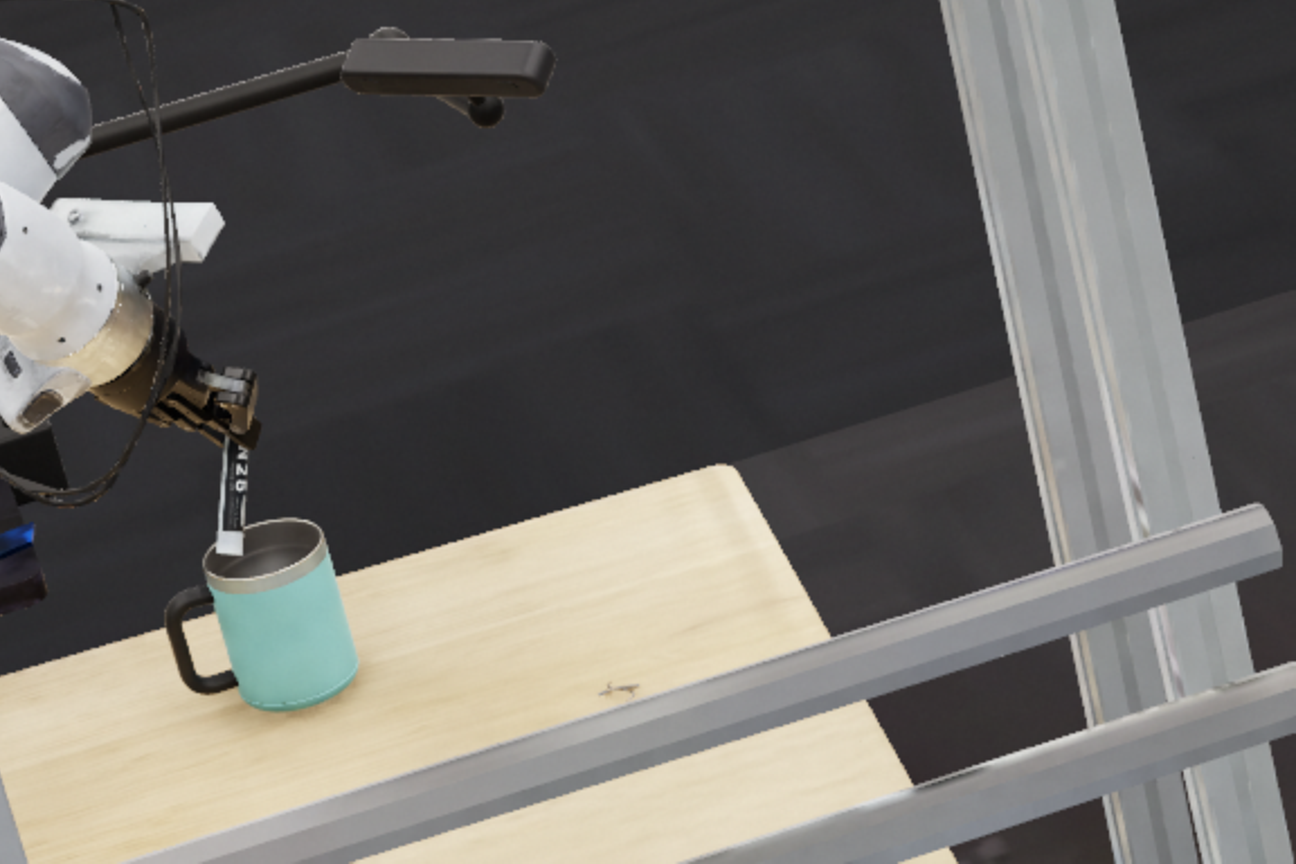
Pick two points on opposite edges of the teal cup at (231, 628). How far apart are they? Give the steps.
True span ~ 12.6 cm
Opposite edges: (171, 646), (341, 598)
Span in the image = sqrt((341 - 171)**2 + (646 - 598)**2) = 177 px
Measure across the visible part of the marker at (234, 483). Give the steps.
True span ~ 7.8 cm
Opposite edges: (229, 553), (237, 443)
Span in the image = sqrt((237 - 229)**2 + (553 - 443)**2) = 110 px
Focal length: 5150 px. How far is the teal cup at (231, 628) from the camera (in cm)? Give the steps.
Depth = focal length * true span / span in the image = 5150 * 12.6 / 177 = 366.6 cm
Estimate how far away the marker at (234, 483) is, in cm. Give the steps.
Depth = focal length * true span / span in the image = 5150 * 7.8 / 110 = 365.2 cm
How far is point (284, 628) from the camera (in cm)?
365.3
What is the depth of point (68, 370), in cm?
346.5
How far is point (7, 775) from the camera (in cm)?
370.1
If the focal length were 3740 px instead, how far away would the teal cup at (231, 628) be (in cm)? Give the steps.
Depth = focal length * true span / span in the image = 3740 * 12.6 / 177 = 266.2 cm
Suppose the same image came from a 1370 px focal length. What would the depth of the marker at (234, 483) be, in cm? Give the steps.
Depth = focal length * true span / span in the image = 1370 * 7.8 / 110 = 97.1 cm
